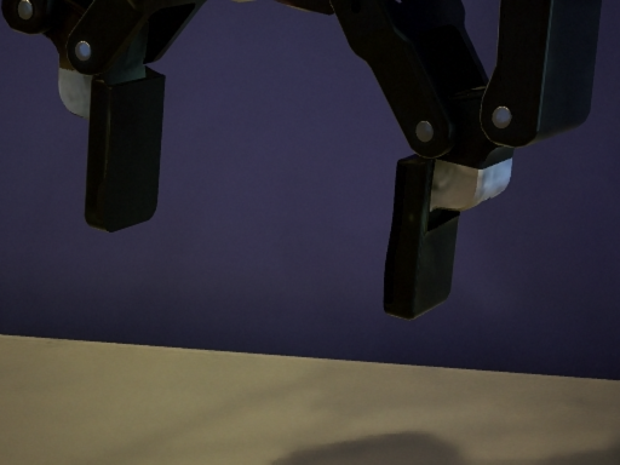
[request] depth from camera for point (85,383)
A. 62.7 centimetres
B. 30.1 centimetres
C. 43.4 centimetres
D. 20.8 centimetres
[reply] A. 62.7 centimetres
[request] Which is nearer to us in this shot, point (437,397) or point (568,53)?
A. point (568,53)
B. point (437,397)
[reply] A. point (568,53)
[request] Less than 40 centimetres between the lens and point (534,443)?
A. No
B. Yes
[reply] A. No
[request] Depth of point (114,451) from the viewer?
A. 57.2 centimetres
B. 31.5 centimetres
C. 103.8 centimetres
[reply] A. 57.2 centimetres
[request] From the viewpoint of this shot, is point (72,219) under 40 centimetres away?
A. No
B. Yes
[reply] A. No
